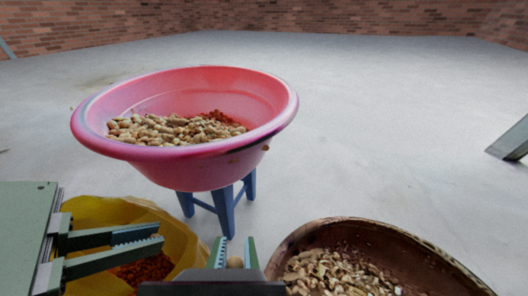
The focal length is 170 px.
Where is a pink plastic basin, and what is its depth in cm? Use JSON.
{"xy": [239, 94], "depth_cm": 48.8}
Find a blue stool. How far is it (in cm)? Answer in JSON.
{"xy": [187, 201], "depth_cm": 53.9}
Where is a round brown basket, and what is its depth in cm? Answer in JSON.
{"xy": [408, 263], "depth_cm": 44.1}
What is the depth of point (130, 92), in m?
0.399
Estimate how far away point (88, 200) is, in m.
0.354
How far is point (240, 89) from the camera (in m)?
0.481
